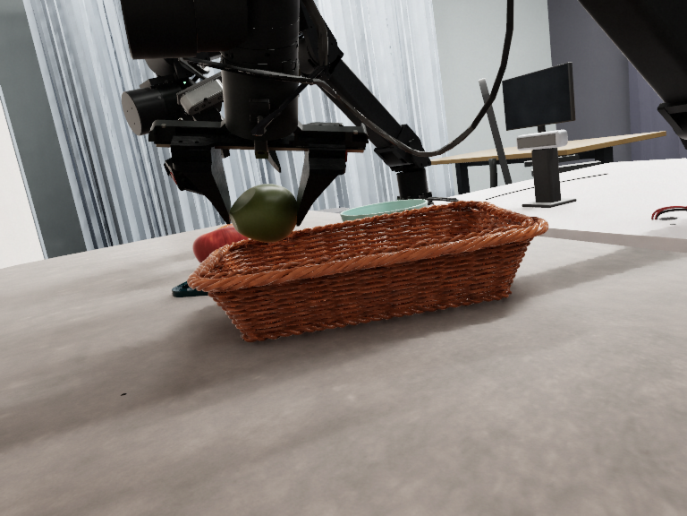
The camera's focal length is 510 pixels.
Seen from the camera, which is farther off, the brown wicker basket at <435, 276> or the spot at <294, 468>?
brown wicker basket at <435, 276>
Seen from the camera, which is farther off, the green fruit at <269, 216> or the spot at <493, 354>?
green fruit at <269, 216>
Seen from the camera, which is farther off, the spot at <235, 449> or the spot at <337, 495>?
spot at <235, 449>
